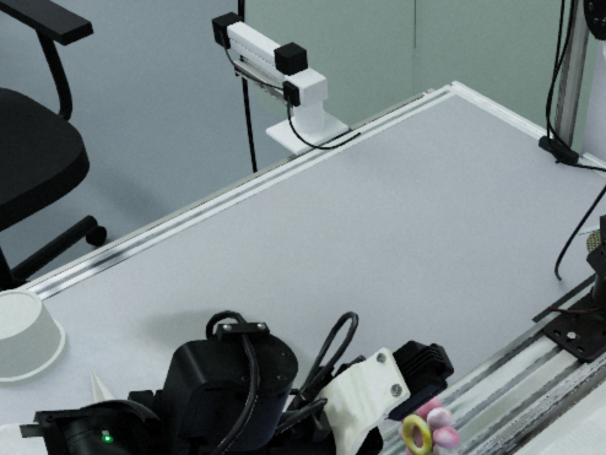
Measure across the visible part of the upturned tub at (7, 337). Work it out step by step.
Real size ~ 11.2 cm
Edge pixels: (1, 291), (31, 383)
Size in the image = sqrt((31 - 1)**2 + (383 - 291)**2) = 97 px
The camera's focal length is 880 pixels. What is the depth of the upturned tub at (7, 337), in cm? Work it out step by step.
Distance = focal length * real size / size in the image = 880 * 11.2 / 97 = 101.6 cm
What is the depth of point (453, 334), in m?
1.035
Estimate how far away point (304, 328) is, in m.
1.044
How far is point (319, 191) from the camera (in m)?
1.235
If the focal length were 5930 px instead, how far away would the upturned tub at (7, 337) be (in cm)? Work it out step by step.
Distance = focal length * real size / size in the image = 5930 * 11.2 / 97 = 684.7 cm
